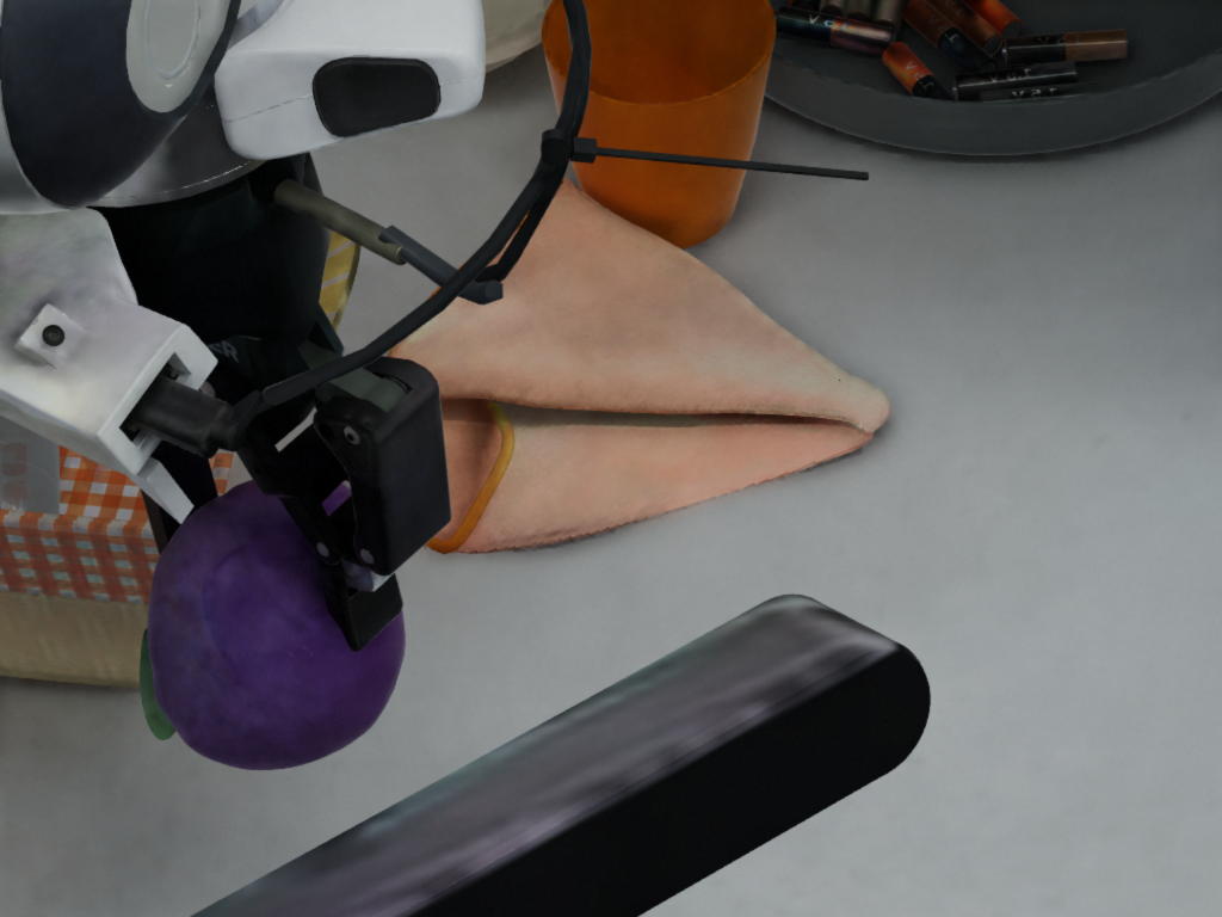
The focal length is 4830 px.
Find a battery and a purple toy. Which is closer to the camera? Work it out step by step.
Battery: at (816, 29), depth: about 173.6 cm
Purple toy: at (261, 635), depth: about 134.6 cm
Comparison: 134.6 < 173.6
Closer: purple toy
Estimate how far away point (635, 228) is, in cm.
165.5
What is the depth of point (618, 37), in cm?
167.9
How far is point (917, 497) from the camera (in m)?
1.59
